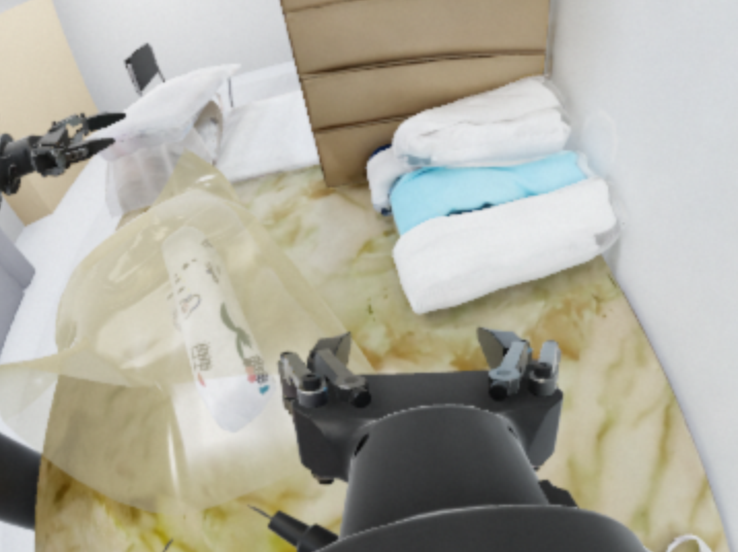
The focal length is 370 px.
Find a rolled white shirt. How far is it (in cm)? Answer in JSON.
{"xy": [471, 254], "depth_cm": 33.2}
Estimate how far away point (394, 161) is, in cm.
43.9
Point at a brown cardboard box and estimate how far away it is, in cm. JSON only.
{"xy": [351, 95], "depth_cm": 41.4}
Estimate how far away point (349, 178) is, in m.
0.51
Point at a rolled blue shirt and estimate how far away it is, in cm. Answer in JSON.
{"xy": [499, 184], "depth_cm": 39.7}
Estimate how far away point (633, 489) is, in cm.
23.2
